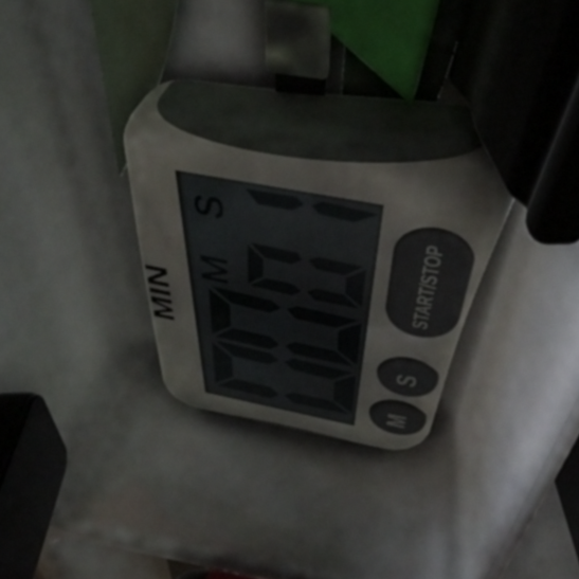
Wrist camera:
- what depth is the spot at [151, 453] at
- 15.7 centimeters
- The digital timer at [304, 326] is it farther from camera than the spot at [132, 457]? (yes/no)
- No
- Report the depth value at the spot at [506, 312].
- 11.0 centimeters
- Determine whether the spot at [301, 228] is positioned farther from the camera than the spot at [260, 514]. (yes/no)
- No
